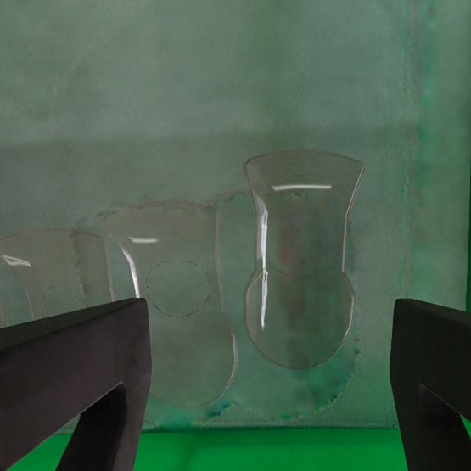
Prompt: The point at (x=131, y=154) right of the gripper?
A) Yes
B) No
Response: B

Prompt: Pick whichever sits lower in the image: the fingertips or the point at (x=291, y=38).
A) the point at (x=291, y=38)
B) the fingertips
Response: B

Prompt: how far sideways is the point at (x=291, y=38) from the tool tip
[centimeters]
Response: 0.6 cm to the right

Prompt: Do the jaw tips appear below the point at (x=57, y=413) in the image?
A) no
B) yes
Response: A

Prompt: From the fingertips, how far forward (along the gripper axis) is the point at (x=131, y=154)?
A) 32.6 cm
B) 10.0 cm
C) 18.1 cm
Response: B

